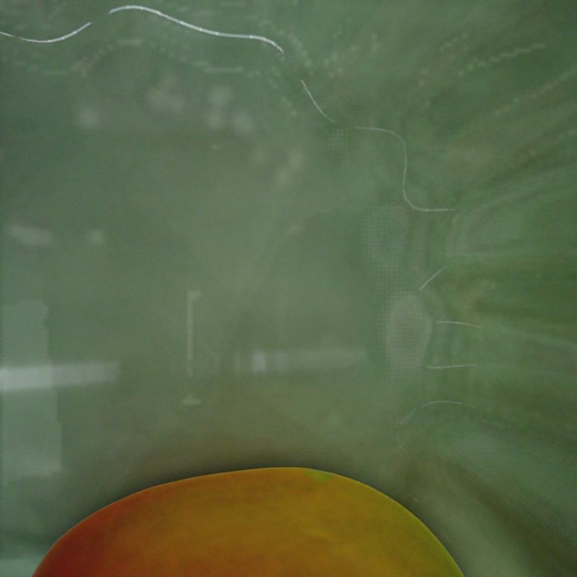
**Tell me the depth offset from the surface at (60,27) to the surface at (526,383). In cm, please.**
My estimate is 2.6 cm.

**The surface at (325,543) is how far from the camera, in cm?**
Looks like 8.0 cm.

**Distance of the surface at (211,49) relative to the surface at (152,576), in cm?**
Approximately 8.3 cm.

**The surface at (325,543) from the surface at (330,148), distance, in cm?**
I get 6.8 cm.

**Would the surface at (150,366) be more than 16 cm from the camera in this shot?**
No.

**What's the depth of the surface at (330,148) in this frame, in cm?**
Approximately 8.7 cm.

**Does the gap between the lens and the surface at (211,49) exceed 3.8 cm?**
Yes.

